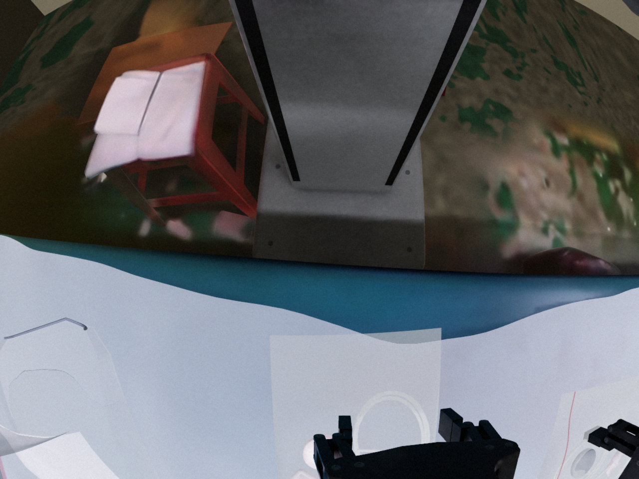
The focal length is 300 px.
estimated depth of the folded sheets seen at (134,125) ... 57.8 cm.
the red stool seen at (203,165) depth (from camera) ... 65.4 cm.
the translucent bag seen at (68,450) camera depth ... 11.9 cm.
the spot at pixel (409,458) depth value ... 10.1 cm.
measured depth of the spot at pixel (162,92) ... 59.6 cm.
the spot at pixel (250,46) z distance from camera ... 25.5 cm.
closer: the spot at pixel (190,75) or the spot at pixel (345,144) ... The spot at pixel (345,144).
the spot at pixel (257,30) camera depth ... 23.4 cm.
